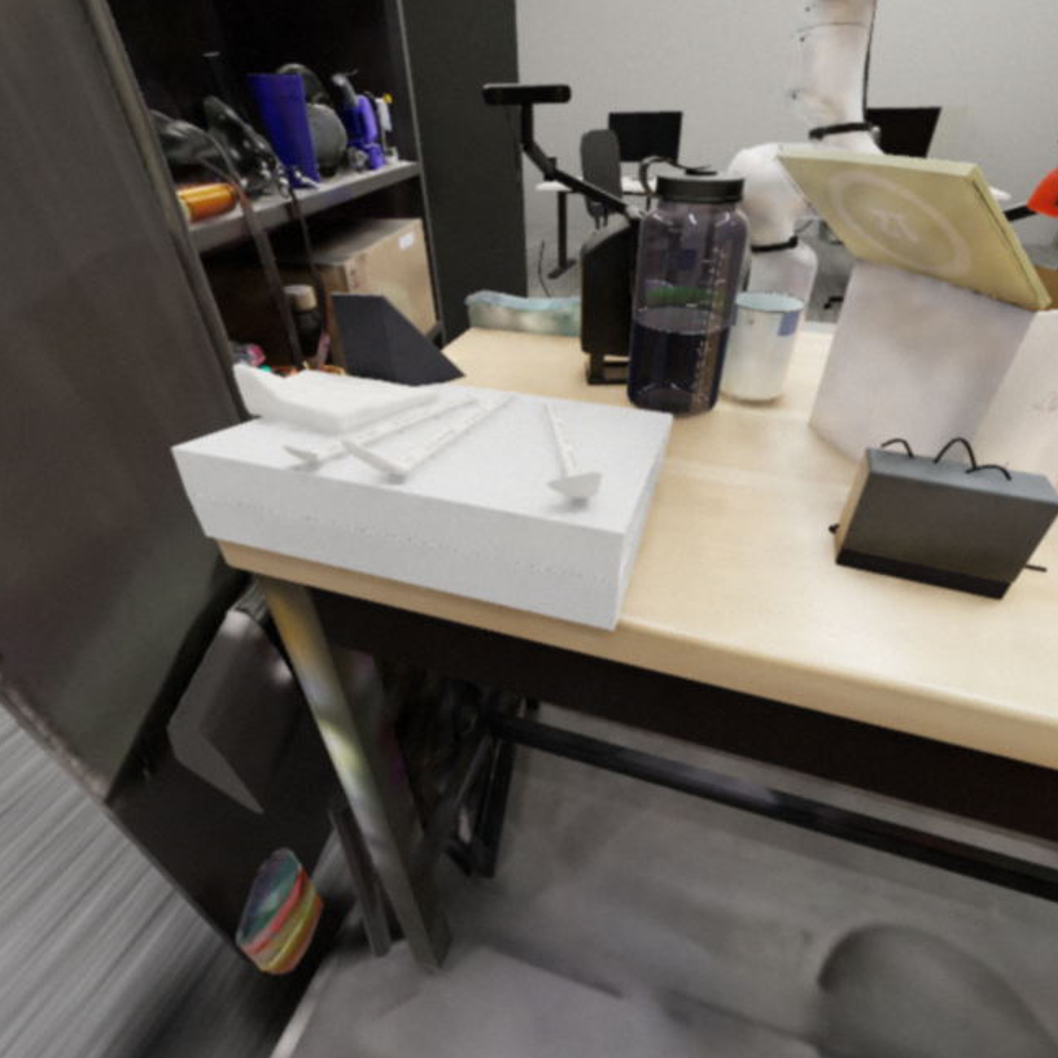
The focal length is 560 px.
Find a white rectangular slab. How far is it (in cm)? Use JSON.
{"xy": [290, 536], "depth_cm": 36.7}
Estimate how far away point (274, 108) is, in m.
0.87
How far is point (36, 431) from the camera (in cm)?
49.9
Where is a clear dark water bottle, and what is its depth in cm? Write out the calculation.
Position in the image: (696, 341)
Endpoints: (634, 305), (733, 313)
Span in the image = √((733 − 634)² + (313 − 305)²) = 99 px
Real span ≈ 8.8 cm
Distance from the camera = focal length × real span / span in the image = 560 × 8.8 / 99 = 49.8 cm
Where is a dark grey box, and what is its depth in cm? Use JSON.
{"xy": [893, 500], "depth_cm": 33.4}
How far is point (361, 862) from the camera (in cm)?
85.5
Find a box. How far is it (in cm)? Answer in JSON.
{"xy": [998, 339], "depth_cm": 34.8}
